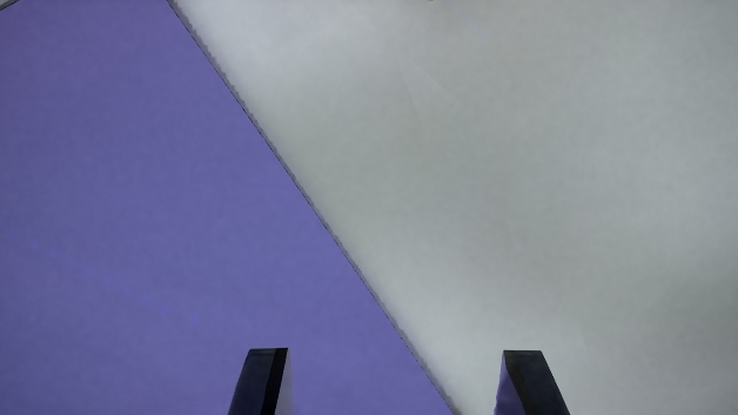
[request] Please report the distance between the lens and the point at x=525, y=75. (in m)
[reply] ~0.200 meters
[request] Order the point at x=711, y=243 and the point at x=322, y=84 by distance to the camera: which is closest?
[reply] the point at x=322, y=84
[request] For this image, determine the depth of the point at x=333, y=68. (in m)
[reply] ~0.191 meters
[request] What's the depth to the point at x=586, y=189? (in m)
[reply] ~0.230 meters
